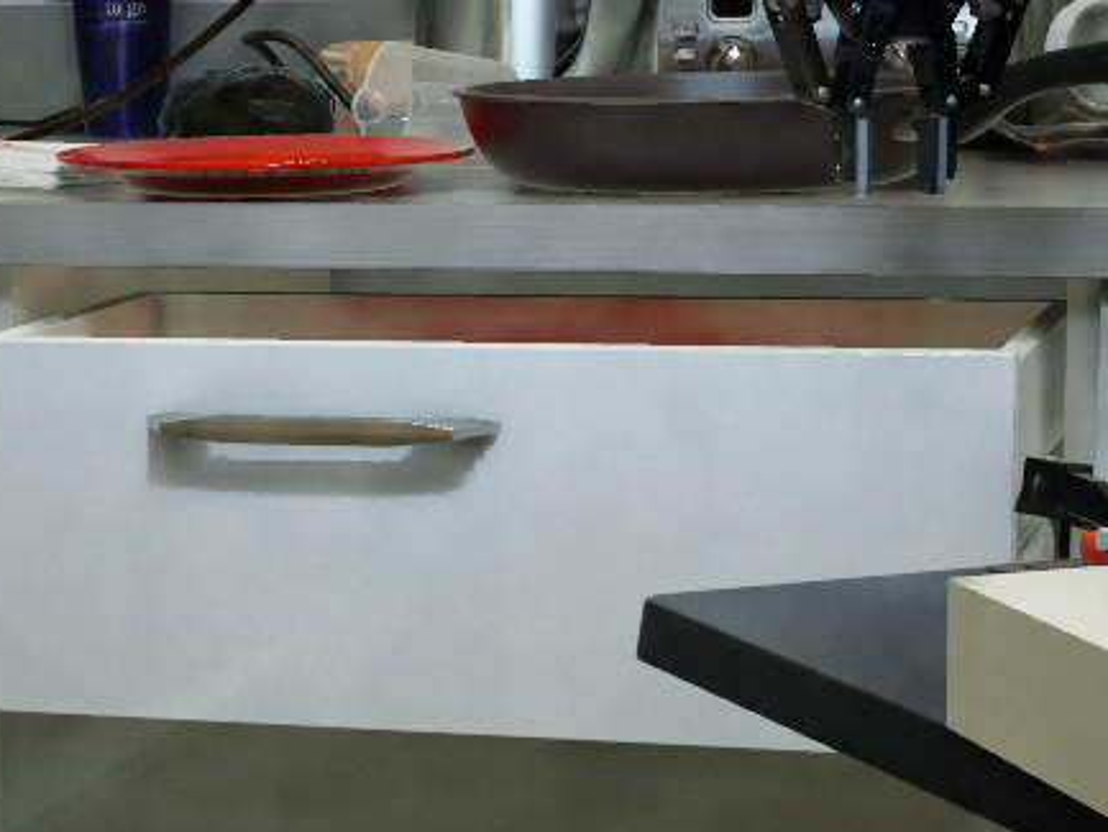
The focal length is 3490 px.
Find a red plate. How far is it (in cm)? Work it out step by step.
Pixel: (272, 165)
Edges: (69, 166), (421, 166)
Size in the image = 421 - 69 = 352 px
True size: about 21.0 cm
Distance = focal length * true size / size in the image = 3490 * 21.0 / 352 = 208.2 cm
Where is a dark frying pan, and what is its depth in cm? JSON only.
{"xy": [740, 108], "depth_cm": 197.6}
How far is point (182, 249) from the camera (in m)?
2.06
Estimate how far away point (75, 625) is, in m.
1.77
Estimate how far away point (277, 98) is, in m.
2.46
